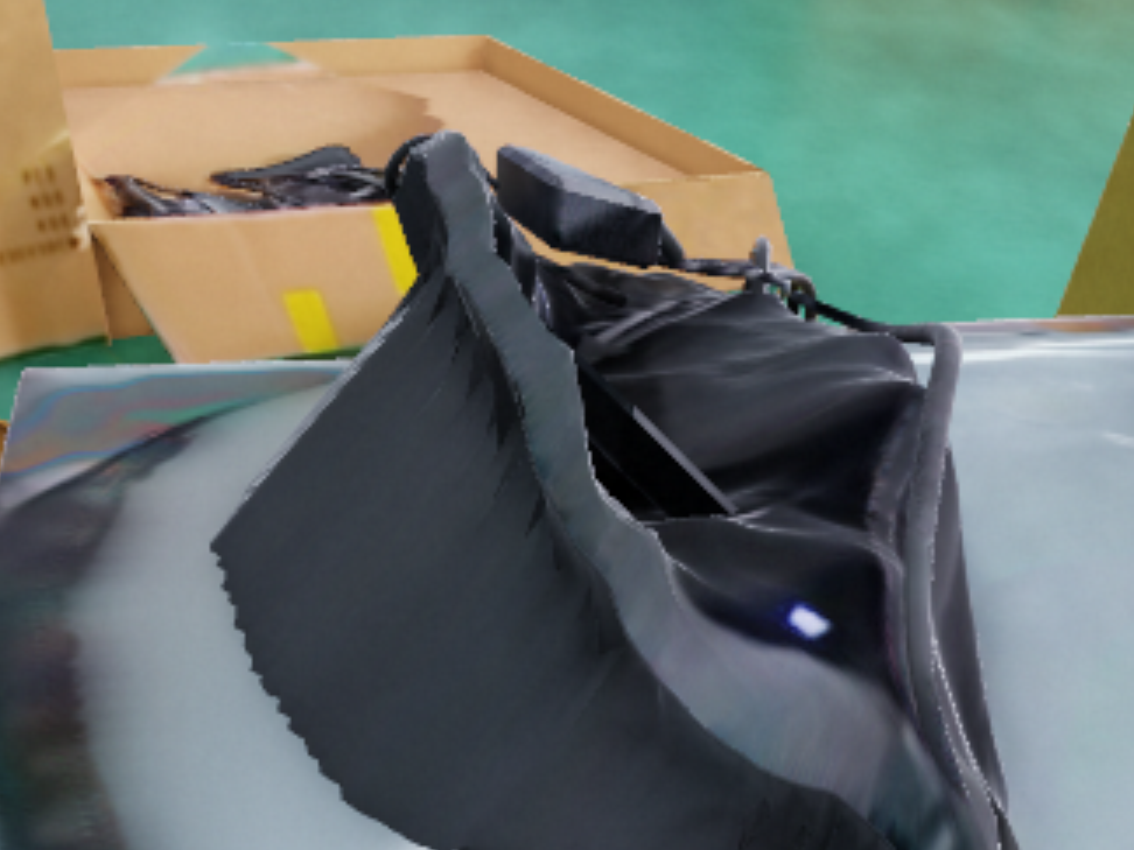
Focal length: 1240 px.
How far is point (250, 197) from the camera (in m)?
1.901
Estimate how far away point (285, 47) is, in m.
2.220
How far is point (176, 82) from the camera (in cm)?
219.8
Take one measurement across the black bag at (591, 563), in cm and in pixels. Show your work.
True size ~ 20.0 cm
Endpoints: (294, 426), (996, 751)
Size in the image = sqrt((996 - 294)**2 + (751 - 426)**2) = 774 px
